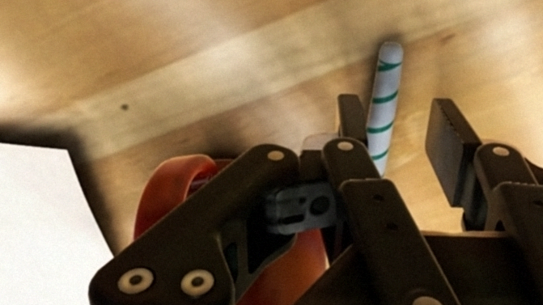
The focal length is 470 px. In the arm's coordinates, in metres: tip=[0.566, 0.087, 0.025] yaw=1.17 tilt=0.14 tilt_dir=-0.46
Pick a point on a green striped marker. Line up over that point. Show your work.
Green striped marker: at (383, 102)
Where the gripper would land: (388, 110)
Offset right in the image ≈ -0.002 m
Offset up in the image ≈ 0.003 m
Image right, in the arm's axes = (cos(yaw), sin(yaw)) = (cos(1.17), sin(1.17)) = (0.390, 0.921)
Image up, in the arm's axes = (-sin(yaw), cos(yaw)) = (-0.921, 0.390)
Move = offset right × image right + offset up × image up = -0.002 × (0.390, 0.921) + 0.003 × (-0.921, 0.390) = (-0.004, -0.001) m
Target = tip + move = (0.566, 0.087) + (-0.004, -0.001) = (0.562, 0.086) m
Length of the move = √((-0.004)² + (-0.001)²) = 0.004 m
Lined up to begin with (within 0.02 m)? 0.004 < 0.02, so yes
